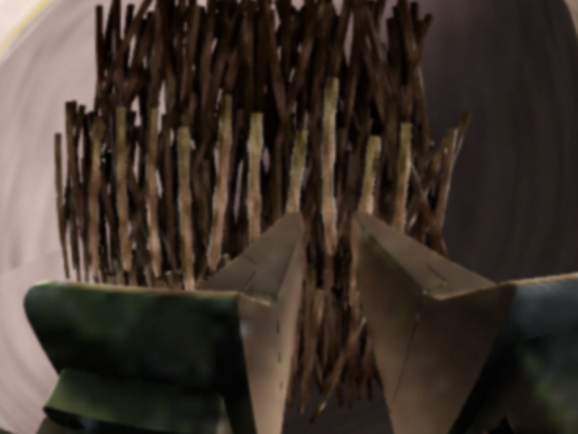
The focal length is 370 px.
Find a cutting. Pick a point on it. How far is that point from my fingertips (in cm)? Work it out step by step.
Where the fingertips would meet: at (326, 228), depth ~ 11.1 cm
Cutting: at (332, 90), depth ~ 16.7 cm
Forward = object depth - fingertip depth = 16.7 - 11.1 = 5.6 cm
Right of the fingertips ~ 0.7 cm
Down from the fingertips ~ -5.9 cm
Straight-line distance = sqrt(forward**2 + right**2 + down**2) = sqrt(5.6**2 + 0.7**2 + (-5.9)**2) = 8.2 cm
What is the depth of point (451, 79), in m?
0.207
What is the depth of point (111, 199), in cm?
18.4
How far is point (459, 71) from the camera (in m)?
0.207
